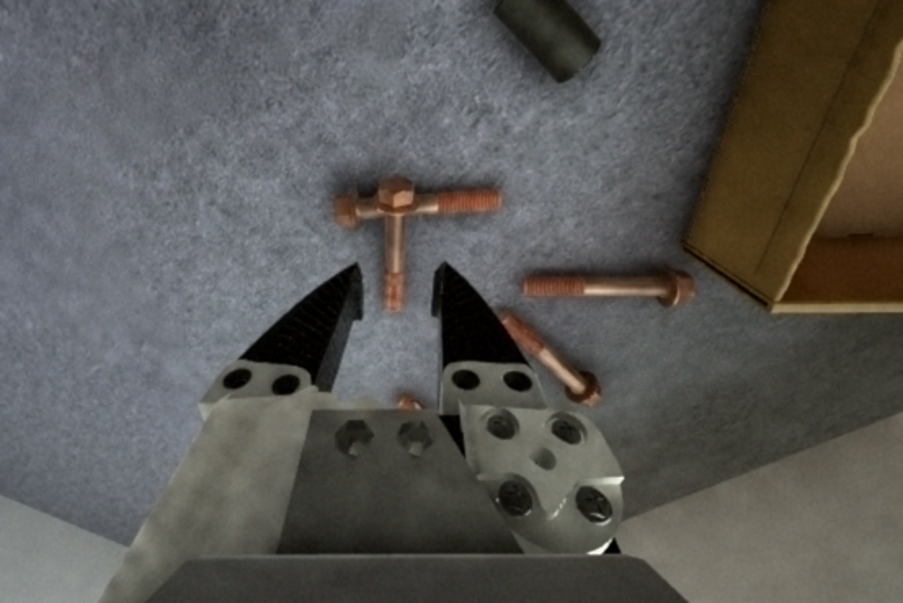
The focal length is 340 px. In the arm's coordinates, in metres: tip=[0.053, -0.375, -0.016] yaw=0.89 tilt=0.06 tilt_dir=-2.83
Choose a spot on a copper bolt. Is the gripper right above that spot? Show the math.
Copper bolt: at (389, 201)
Where the gripper would land: (427, 235)
Error right in the picture ≈ -0.017 m
Error up in the picture ≈ 0.025 m
Picture right, in the arm's axes = (cos(yaw), sin(yaw)) = (cos(0.89), sin(0.89)) = (0.629, 0.777)
Picture up, in the arm's axes = (-sin(yaw), cos(yaw)) = (-0.777, 0.629)
Move = error right × picture right + error up × picture up = -0.017 × (0.629, 0.777) + 0.025 × (-0.777, 0.629) = (-0.030, 0.003) m
New position = tip + move = (0.053, -0.375) + (-0.030, 0.003) = (0.023, -0.372) m
Distance to move = √((-0.030)² + 0.003²) = 0.030 m
Lined up (within 0.02 m)? 0.030 ≥ 0.02, so no
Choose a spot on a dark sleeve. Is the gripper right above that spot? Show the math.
Dark sleeve: at (524, 4)
Where the gripper would land: (427, 235)
Error right in the picture ≈ 0.026 m
Error up in the picture ≈ 0.092 m
Picture right, in the arm's axes = (cos(yaw), sin(yaw)) = (cos(0.89), sin(0.89)) = (0.629, 0.777)
Picture up, in the arm's axes = (-sin(yaw), cos(yaw)) = (-0.777, 0.629)
Move = error right × picture right + error up × picture up = 0.026 × (0.629, 0.777) + 0.092 × (-0.777, 0.629) = (-0.055, 0.078) m
New position = tip + move = (0.053, -0.375) + (-0.055, 0.078) = (-0.002, -0.297) m
Distance to move = √((-0.055)² + 0.078²) = 0.095 m
Lined up (within 0.02 m)? 0.095 ≥ 0.02, so no
